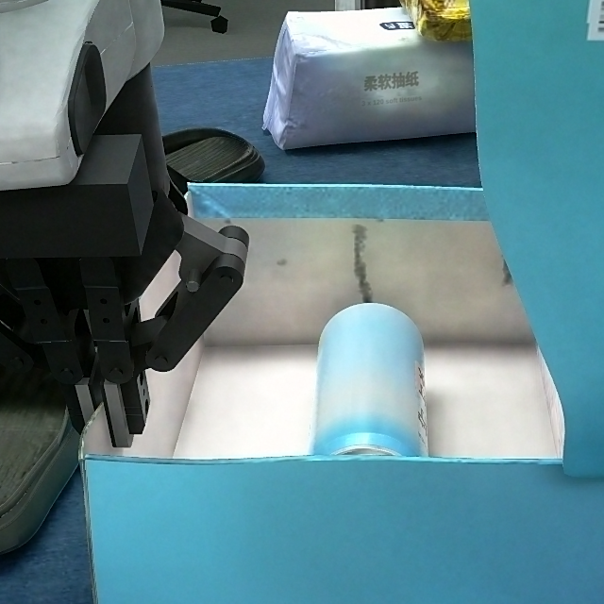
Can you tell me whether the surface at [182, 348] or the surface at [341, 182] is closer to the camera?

It looks like the surface at [182, 348] is nearer.

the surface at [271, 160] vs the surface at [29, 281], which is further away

The surface at [271, 160] sits farther back.

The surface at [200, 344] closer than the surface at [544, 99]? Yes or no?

no

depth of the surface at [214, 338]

It's about 76.0 cm away.

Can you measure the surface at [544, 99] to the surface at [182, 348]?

My estimate is 16.7 cm.

